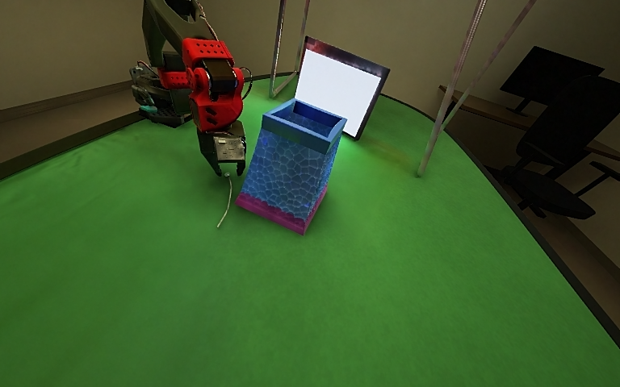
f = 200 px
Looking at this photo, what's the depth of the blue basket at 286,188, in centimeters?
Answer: 29.5
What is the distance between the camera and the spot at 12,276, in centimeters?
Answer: 20.4
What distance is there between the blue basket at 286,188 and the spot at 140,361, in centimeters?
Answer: 22.7
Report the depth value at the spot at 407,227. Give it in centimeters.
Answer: 39.8
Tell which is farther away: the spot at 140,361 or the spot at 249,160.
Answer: spot at 249,160
